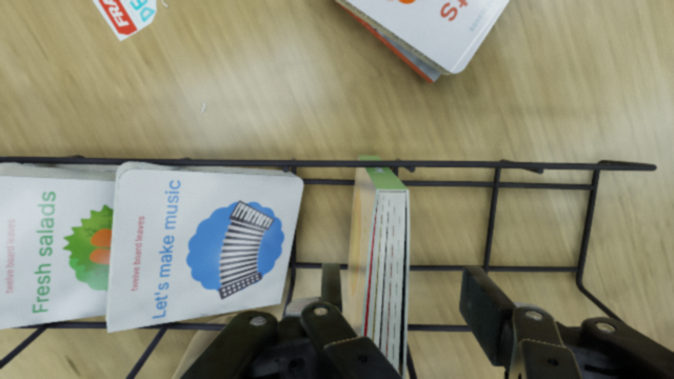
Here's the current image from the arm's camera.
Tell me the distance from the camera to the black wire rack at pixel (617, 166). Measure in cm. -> 20.1 cm.
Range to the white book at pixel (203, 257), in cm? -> It's about 21.4 cm away.
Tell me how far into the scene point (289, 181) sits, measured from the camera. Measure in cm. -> It's about 22.9 cm away.
